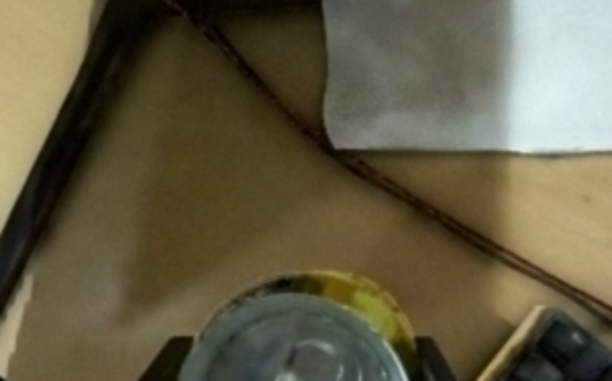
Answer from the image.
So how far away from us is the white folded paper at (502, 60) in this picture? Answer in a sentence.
From the viewpoint of this photo, the white folded paper at (502, 60) is 11.3 inches away.

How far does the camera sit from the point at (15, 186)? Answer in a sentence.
The camera sees the point at (15, 186) at a depth of 11.0 inches.

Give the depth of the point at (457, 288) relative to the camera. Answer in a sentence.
From where the picture was taken, the point at (457, 288) is about 9.6 inches away.

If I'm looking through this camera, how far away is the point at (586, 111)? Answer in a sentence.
Along the camera's viewing axis, the point at (586, 111) is 10.7 inches out.

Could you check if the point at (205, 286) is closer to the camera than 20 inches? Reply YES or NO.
YES

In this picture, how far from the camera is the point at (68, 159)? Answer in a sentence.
The depth of the point at (68, 159) is 10.7 inches.

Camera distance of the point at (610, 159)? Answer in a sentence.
The camera sees the point at (610, 159) at a depth of 10.4 inches.

